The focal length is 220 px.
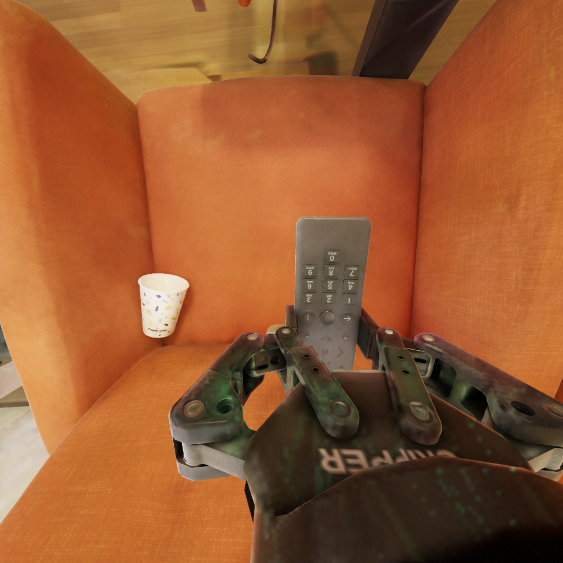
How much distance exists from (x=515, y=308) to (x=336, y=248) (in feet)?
0.896

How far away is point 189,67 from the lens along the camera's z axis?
88.1 cm

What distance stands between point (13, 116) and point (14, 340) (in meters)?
0.273

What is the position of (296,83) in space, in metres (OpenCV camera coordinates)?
(0.028, -0.369, 0.407)

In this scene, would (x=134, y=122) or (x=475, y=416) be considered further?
(x=134, y=122)

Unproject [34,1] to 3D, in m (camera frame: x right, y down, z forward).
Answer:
(-0.994, -1.127, 0.882)

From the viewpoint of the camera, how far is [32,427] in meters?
0.500

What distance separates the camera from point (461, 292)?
32.5 centimetres

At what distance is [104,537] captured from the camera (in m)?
0.207

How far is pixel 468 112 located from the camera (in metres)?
0.305

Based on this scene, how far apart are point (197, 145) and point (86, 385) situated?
17.72 inches

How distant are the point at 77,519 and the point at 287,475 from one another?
321 millimetres

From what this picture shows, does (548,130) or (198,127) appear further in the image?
(198,127)

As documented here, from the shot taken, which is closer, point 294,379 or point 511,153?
point 294,379

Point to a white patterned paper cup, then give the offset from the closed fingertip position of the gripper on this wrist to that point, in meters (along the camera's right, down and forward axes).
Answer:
(166, 302), offset (-0.244, 0.012, 0.233)

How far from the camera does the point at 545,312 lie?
247 millimetres

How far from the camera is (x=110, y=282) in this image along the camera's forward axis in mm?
369

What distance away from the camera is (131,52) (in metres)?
0.885
